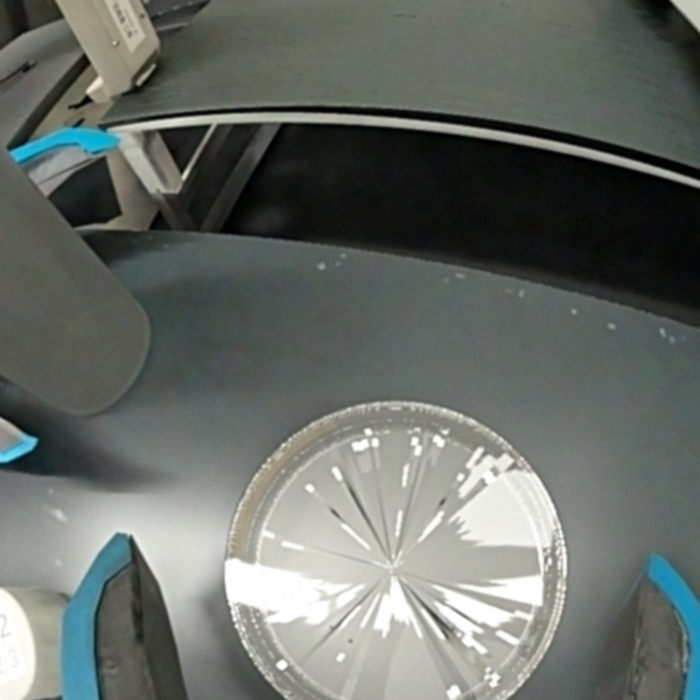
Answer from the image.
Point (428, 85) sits 9.0 inches from the camera.
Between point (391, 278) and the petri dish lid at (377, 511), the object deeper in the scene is point (391, 278).
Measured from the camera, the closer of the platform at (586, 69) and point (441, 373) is point (441, 373).
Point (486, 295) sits 6.8 inches from the camera.
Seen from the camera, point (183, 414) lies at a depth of 6.7 inches.
